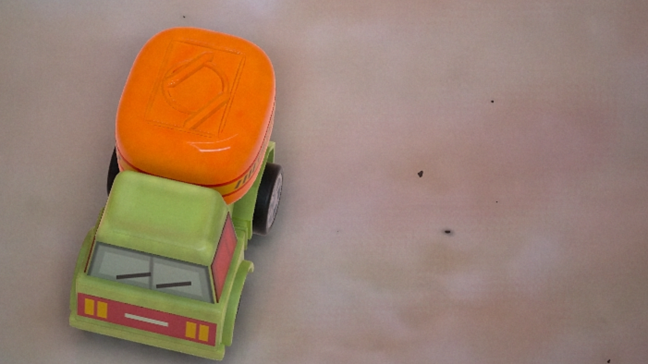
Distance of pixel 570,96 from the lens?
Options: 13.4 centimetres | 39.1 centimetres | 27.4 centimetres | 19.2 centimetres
39.1 centimetres
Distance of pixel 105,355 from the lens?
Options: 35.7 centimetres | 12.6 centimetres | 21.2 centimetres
35.7 centimetres
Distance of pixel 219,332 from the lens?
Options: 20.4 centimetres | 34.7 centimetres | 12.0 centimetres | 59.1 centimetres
34.7 centimetres
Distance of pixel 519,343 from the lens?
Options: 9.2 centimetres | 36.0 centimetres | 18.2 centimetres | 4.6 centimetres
36.0 centimetres
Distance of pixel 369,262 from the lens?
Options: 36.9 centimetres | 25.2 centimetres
36.9 centimetres
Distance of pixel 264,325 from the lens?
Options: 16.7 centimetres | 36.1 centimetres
36.1 centimetres
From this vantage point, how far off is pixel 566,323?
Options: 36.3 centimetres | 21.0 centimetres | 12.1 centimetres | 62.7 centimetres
36.3 centimetres
